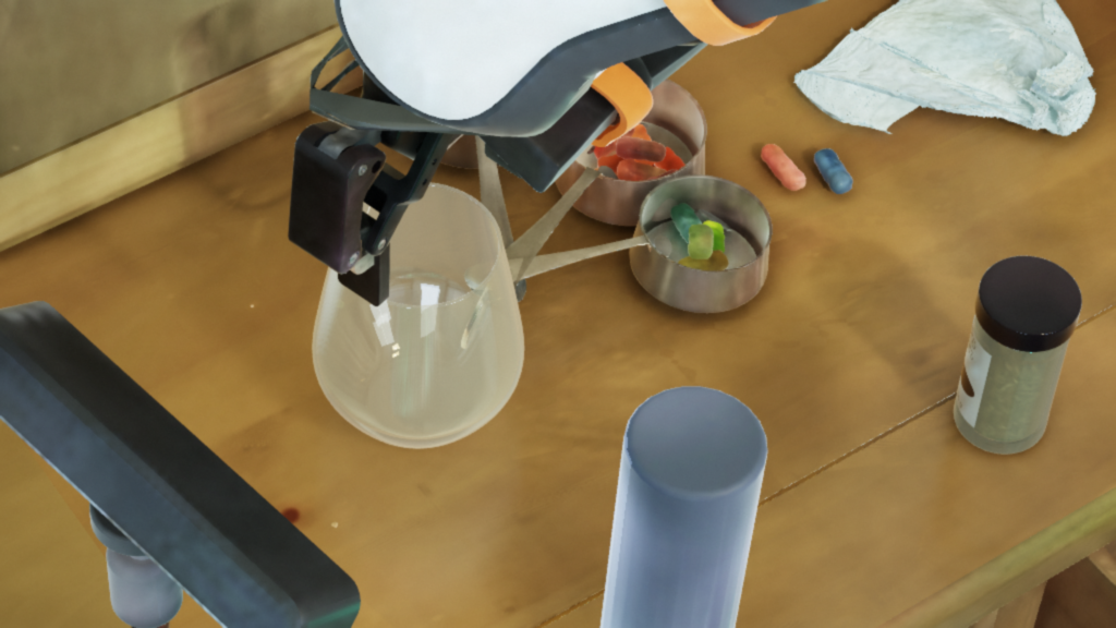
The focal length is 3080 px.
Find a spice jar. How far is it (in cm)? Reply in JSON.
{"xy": [1004, 394], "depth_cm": 133.2}
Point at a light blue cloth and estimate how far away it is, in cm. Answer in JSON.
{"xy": [1020, 44], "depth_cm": 151.6}
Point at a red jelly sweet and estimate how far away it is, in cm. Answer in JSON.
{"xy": [630, 151], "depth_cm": 144.3}
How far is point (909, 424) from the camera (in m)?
1.38
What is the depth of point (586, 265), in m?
1.43
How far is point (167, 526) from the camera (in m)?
1.03
